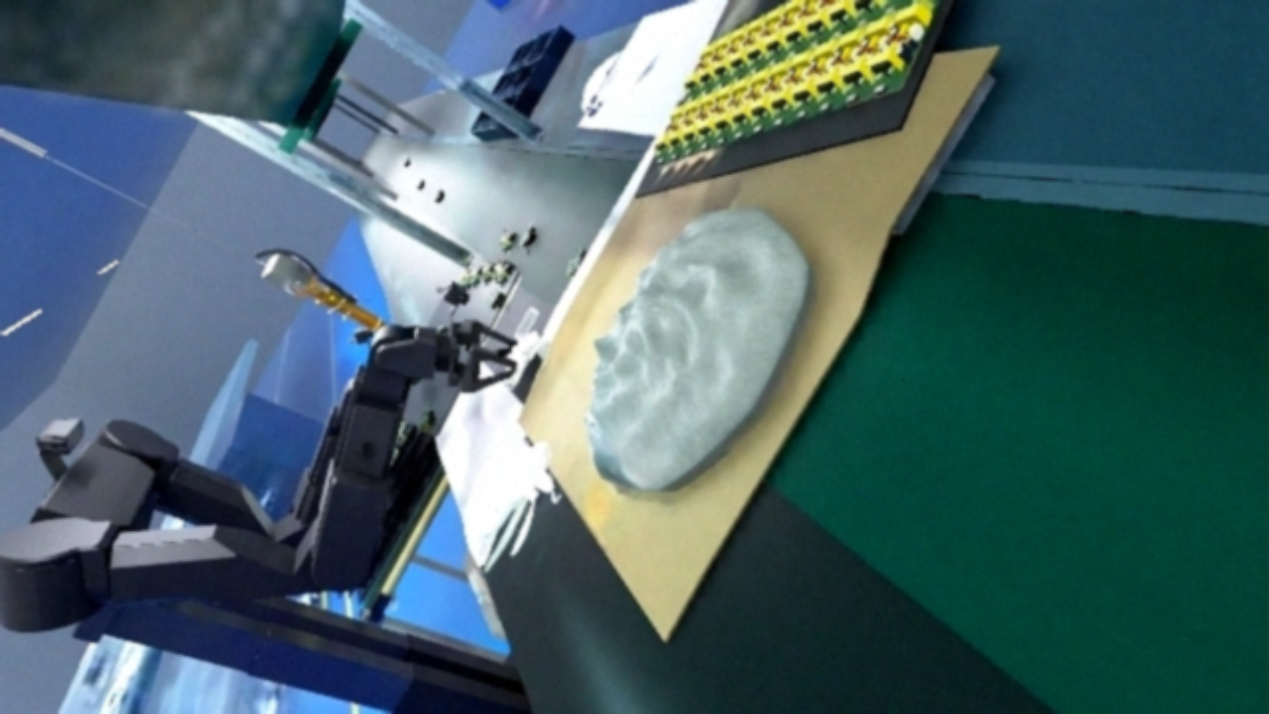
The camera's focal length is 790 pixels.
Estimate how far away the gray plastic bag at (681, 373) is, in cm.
74.9
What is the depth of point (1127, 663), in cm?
37.4
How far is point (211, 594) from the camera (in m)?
1.092
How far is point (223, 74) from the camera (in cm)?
47.1
